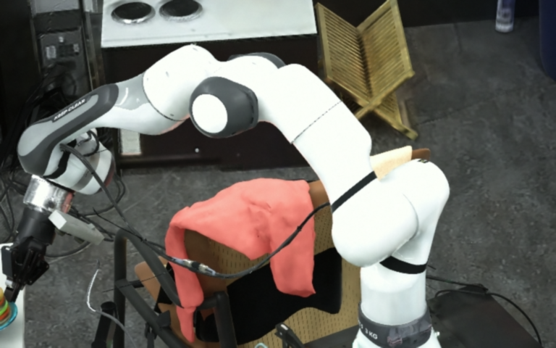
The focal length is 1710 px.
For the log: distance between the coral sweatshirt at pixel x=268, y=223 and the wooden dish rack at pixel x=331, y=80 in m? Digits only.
1.84

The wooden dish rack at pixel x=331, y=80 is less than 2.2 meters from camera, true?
no

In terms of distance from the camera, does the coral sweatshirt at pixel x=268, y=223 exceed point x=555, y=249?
no

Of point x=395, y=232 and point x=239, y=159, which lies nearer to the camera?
point x=395, y=232

